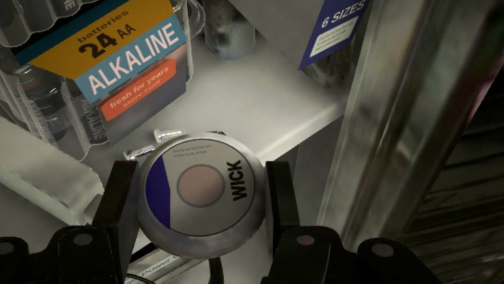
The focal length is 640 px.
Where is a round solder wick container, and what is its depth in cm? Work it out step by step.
Location: (190, 207)
Opposite edges: (138, 196), (265, 196)
Size in the image = 265 - 138 = 127 px
Physical size ≈ 4.0 cm
Distance from the camera = focal length · physical size / size in the image = 640 · 4.0 / 127 = 20.2 cm
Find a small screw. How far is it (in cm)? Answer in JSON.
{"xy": [157, 135], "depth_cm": 26.0}
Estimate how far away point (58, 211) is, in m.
0.24
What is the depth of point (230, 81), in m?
0.28
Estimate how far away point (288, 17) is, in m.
0.22
